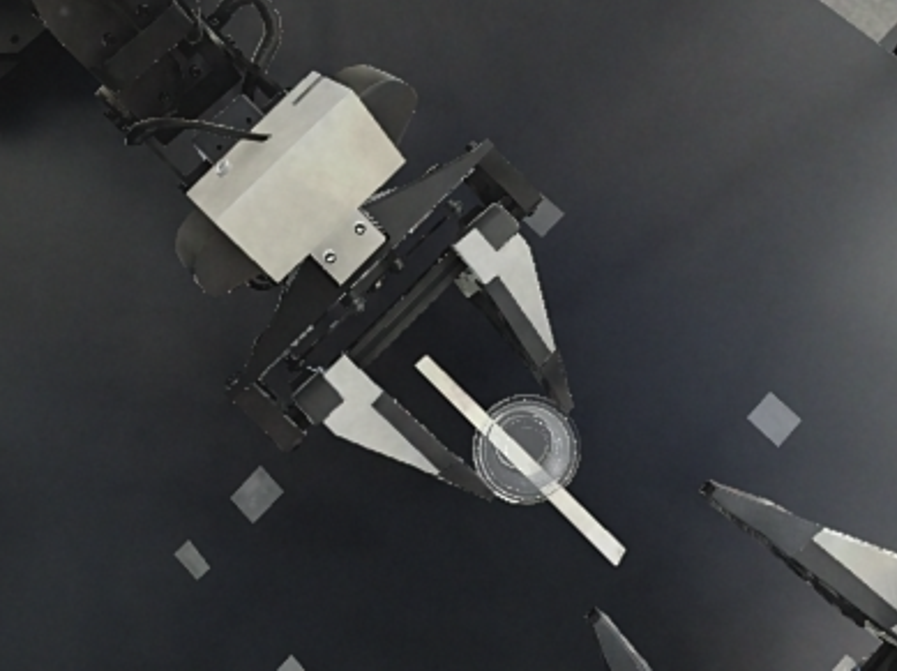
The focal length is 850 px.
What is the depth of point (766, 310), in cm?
46.8
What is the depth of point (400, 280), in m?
0.481
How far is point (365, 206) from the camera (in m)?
0.338
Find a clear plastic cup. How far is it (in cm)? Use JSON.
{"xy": [510, 446], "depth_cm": 34.9}
